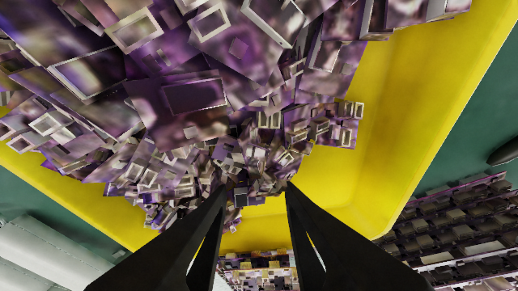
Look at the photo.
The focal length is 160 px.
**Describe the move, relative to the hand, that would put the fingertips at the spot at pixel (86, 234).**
Left by 216 millimeters; down by 111 millimeters; forward by 38 millimeters

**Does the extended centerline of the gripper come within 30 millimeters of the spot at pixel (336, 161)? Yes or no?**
No

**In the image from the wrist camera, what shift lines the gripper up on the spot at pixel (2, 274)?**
Left by 296 millimeters; down by 135 millimeters

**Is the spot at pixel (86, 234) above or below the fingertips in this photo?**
Below

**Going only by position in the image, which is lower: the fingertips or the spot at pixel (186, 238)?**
The spot at pixel (186, 238)

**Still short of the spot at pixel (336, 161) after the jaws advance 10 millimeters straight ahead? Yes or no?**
Yes

